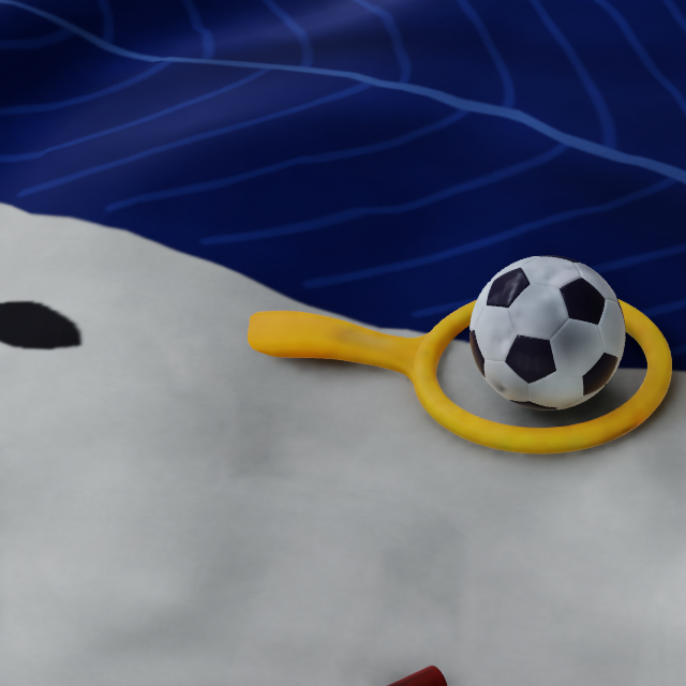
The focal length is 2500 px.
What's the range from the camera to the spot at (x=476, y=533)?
552 millimeters

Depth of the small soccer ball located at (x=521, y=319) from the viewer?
564 millimeters

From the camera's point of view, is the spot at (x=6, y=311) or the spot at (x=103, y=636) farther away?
the spot at (x=6, y=311)

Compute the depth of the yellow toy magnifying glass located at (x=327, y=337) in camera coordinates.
603 millimeters

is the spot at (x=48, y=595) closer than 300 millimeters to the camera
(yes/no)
no

